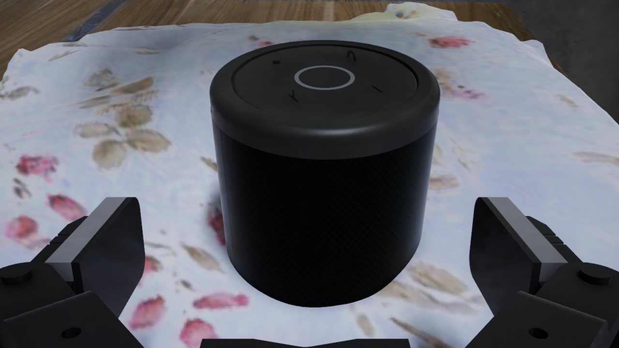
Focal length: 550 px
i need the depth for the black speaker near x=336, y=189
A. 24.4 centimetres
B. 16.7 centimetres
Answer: B
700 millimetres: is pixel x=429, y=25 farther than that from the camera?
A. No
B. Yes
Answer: A
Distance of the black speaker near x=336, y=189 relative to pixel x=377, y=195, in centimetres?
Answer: 1.4 centimetres.
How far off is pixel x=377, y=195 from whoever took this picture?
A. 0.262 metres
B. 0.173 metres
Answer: B
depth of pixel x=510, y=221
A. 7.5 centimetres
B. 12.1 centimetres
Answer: B
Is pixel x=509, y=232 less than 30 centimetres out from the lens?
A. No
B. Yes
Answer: B
